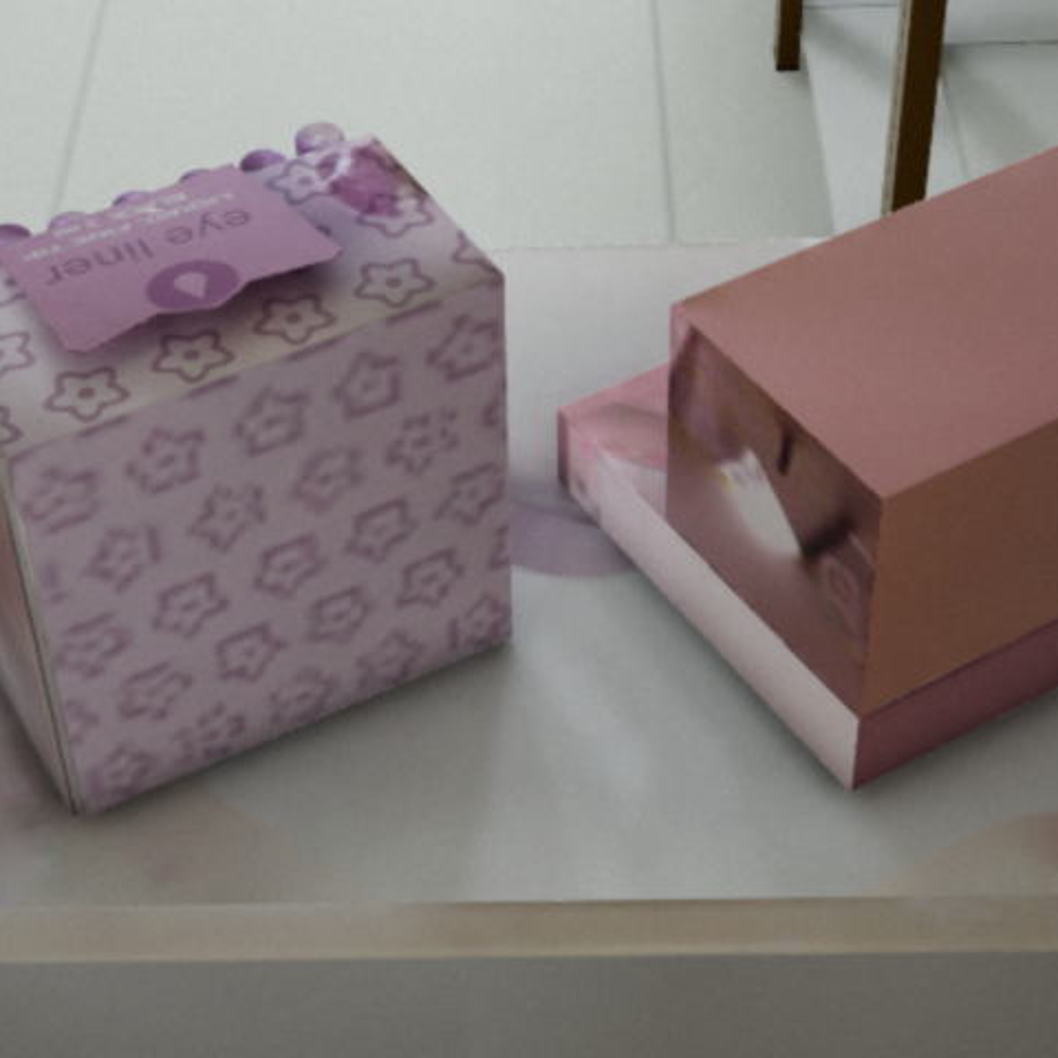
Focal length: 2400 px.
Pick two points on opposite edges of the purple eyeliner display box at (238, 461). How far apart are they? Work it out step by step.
Real size ≈ 14.6 cm
Opposite edges: (126, 192), (342, 707)
Apparent size = √((342 − 126)² + (707 − 192)²) = 558 px
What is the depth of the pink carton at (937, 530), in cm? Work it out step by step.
Real size ≈ 13.1 cm
Opposite edges: (819, 242), (1011, 710)
Apparent size = √((1011 − 819)² + (710 − 242)²) = 506 px
Depth = focal length × real size / apparent size = 2400 × 13.1 / 506 = 62.1 cm
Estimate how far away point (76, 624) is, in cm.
57.0
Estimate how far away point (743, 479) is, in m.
0.595
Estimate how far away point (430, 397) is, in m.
0.580
